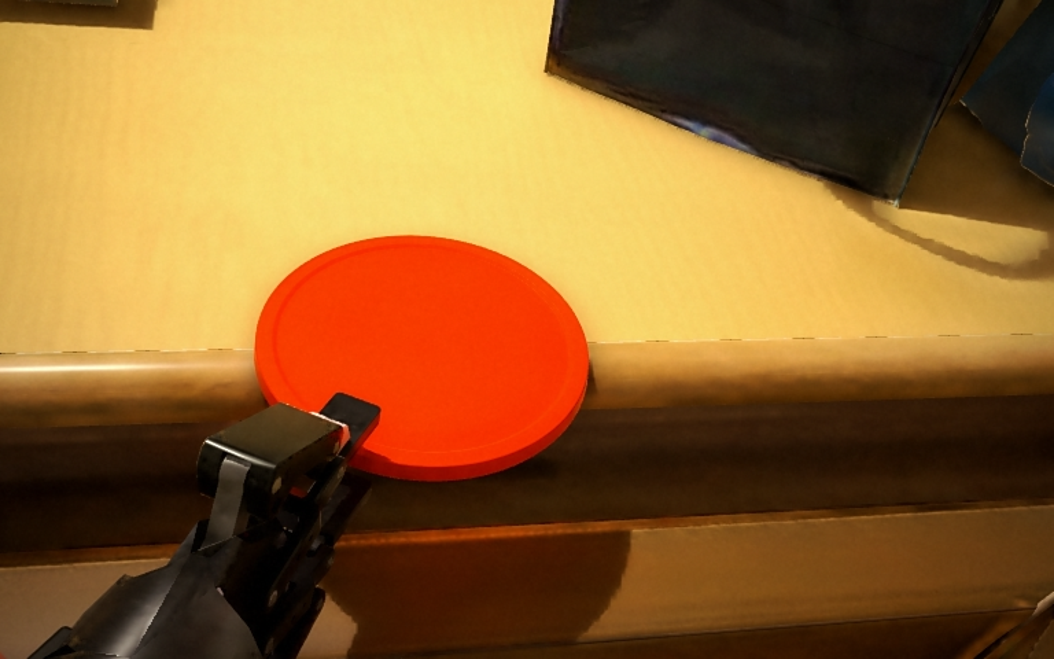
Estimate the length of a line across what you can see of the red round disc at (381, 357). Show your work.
Physical size ≈ 15.6 cm
Endpoints: (254, 357), (588, 357)
Size in pixels = 588 − 254 = 334 px
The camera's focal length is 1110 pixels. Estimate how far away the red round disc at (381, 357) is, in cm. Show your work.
Depth = focal length × physical size ÷ size in pixels = 1110 × 15.6 ÷ 334 = 51.8 cm
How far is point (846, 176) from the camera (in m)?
0.691
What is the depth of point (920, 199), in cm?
69.8
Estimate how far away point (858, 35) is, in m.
0.652
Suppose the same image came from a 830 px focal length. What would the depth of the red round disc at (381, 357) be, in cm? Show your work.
Depth = focal length × physical size ÷ size in pixels = 830 × 15.6 ÷ 334 = 38.8 cm
